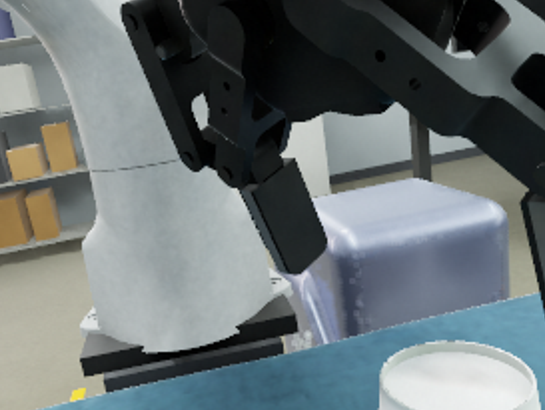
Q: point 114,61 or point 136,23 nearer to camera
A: point 136,23
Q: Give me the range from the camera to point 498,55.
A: Roughly 11.2 cm from the viewpoint.
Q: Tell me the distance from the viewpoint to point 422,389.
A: 20.6 cm or so.
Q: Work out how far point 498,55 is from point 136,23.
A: My estimate is 10.6 cm.
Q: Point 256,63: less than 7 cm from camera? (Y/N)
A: N
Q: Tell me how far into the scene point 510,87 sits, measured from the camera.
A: It's roughly 10.8 cm from the lens.
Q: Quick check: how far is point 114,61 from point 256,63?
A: About 26.0 cm.
